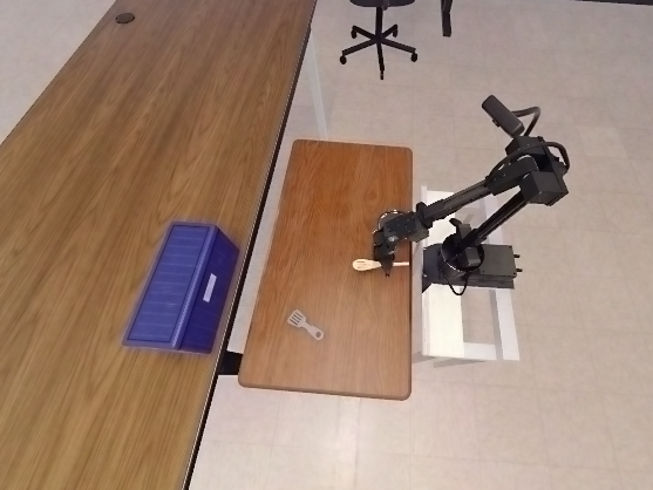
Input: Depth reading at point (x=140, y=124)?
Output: Approx. 912 millimetres
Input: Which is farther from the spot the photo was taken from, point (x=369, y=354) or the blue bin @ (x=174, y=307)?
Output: Point (x=369, y=354)
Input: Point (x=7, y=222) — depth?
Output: Approx. 799 millimetres
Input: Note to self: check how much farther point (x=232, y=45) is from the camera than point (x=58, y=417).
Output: Approx. 484 millimetres
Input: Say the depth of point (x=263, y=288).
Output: Approx. 730 millimetres
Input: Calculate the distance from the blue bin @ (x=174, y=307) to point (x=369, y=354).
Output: Approx. 404 millimetres
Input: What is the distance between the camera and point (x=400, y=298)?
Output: Approx. 664 millimetres
